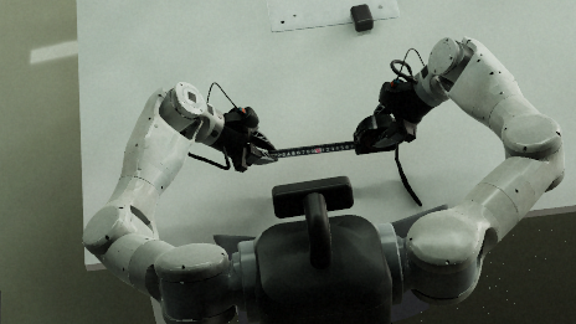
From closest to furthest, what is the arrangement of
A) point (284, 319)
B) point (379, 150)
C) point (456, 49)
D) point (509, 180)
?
point (284, 319), point (509, 180), point (456, 49), point (379, 150)

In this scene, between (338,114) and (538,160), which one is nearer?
(538,160)

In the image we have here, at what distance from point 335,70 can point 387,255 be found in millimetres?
970

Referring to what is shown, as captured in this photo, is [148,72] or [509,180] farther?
[148,72]

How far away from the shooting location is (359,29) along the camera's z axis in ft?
9.722

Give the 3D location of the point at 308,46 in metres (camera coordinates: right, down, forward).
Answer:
(0.047, -0.264, 2.961)

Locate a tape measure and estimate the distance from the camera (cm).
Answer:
(365, 135), 259.0 cm

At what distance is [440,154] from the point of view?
276.5cm

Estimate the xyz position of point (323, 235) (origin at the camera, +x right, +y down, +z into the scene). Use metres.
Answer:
(0.053, 0.110, 1.934)

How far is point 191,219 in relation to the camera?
8.843ft

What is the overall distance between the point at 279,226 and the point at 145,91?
0.957m

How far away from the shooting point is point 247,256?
2020 millimetres

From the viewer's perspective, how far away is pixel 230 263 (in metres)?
2.061

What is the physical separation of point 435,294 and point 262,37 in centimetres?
108.7

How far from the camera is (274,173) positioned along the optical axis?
2.755 metres

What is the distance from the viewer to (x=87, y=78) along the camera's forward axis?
2.933m

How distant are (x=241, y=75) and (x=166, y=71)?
0.560 ft

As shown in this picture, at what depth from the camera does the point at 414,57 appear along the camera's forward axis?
9.603ft
